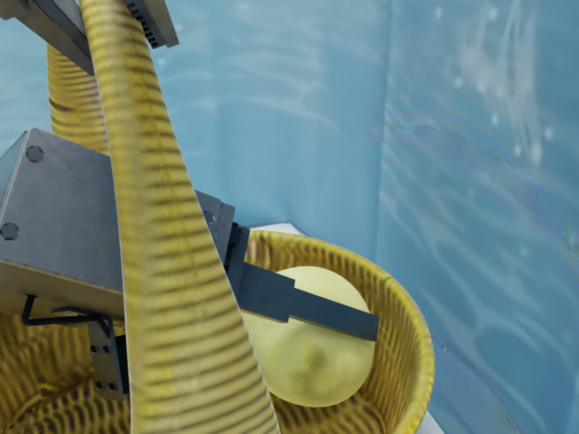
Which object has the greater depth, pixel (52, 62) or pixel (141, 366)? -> Pixel (52, 62)
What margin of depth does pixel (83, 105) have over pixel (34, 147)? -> Approx. 6.2 inches
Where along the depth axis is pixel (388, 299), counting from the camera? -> Approx. 14.0 inches
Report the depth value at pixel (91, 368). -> Approx. 16.1 inches
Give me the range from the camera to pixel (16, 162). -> Approx. 7.8 inches
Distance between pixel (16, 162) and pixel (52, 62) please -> Approx. 6.3 inches
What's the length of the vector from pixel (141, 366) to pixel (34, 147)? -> Approx. 3.4 inches
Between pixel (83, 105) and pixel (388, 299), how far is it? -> Approx. 7.9 inches
